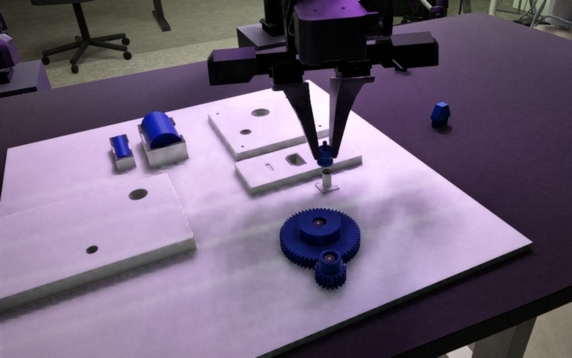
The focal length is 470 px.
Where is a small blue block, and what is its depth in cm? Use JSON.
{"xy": [440, 109], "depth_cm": 51.0}
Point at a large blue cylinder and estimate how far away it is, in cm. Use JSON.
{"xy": [165, 135], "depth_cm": 47.0}
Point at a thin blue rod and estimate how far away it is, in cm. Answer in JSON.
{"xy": [119, 144], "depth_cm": 49.3}
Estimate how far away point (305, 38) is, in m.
0.317
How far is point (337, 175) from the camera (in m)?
0.444
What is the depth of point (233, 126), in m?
0.525
